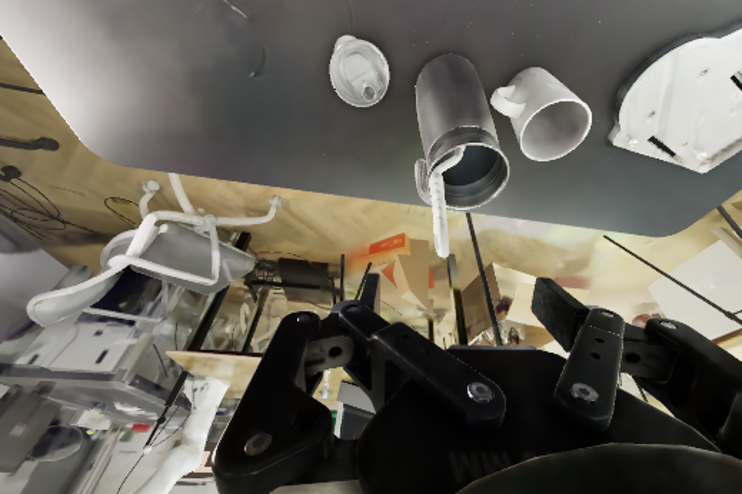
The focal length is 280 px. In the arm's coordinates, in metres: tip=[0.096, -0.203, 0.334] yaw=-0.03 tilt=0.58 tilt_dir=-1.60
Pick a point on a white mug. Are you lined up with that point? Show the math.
White mug: at (546, 129)
Spot straight below the gripper: (424, 62)
Gap right in the picture ≈ 0.187 m
Gap up in the picture ≈ -0.063 m
Picture right, in the arm's axes = (cos(yaw), sin(yaw)) = (cos(-0.03), sin(-0.03)) = (1.000, -0.030)
Picture up, in the arm's axes = (-sin(yaw), cos(yaw)) = (0.030, 1.000)
Move = gap right * picture right + gap up * picture up = 0.187 * (1.000, -0.030) + (-0.063) * (0.030, 1.000) = (0.185, -0.069) m
Target = tip + move = (0.096, -0.203) + (0.185, -0.069) = (0.281, -0.272) m
Distance to move = sqrt(0.185^2 + (-0.069)^2) = 0.197 m
Lined up (within 0.02 m)? 0.197 >= 0.02, so no
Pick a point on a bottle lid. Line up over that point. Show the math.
Bottle lid: at (355, 72)
Spot straight below the gripper: (424, 62)
Gap right in the picture ≈ -0.101 m
Gap up in the picture ≈ -0.012 m
Picture right, in the arm's axes = (cos(yaw), sin(yaw)) = (cos(-0.03), sin(-0.03)) = (1.000, -0.030)
Picture up, in the arm's axes = (-sin(yaw), cos(yaw)) = (0.030, 1.000)
Move = gap right * picture right + gap up * picture up = -0.101 * (1.000, -0.030) + (-0.012) * (0.030, 1.000) = (-0.101, -0.009) m
Target = tip + move = (0.096, -0.203) + (-0.101, -0.009) = (-0.005, -0.212) m
Distance to move = sqrt((-0.101)^2 + (-0.009)^2) = 0.101 m
Lined up before moving (within 0.02 m)? 0.101 >= 0.02, so no
